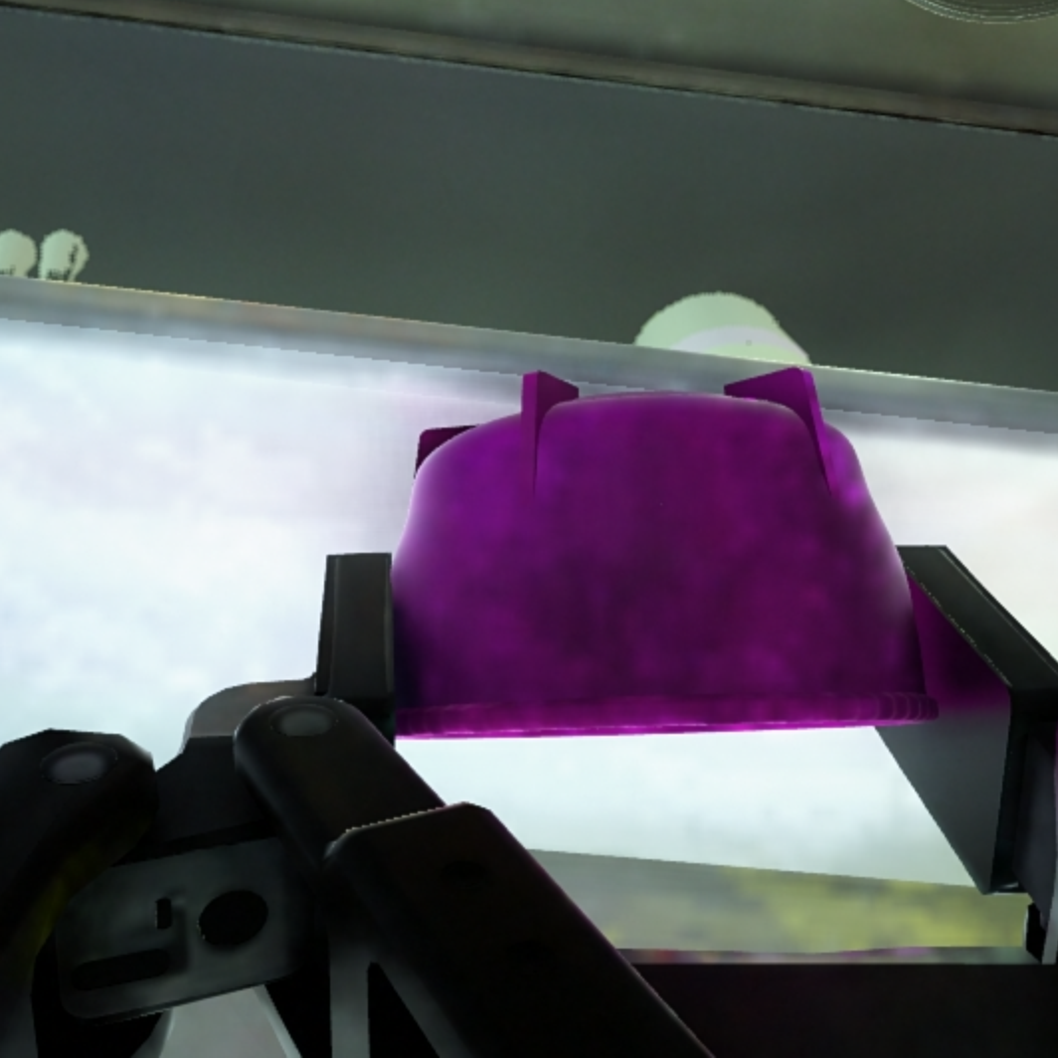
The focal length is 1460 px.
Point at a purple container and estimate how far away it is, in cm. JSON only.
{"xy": [760, 639], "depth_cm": 13.1}
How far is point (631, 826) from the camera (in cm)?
23.2
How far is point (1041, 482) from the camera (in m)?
0.193
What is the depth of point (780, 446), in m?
0.141
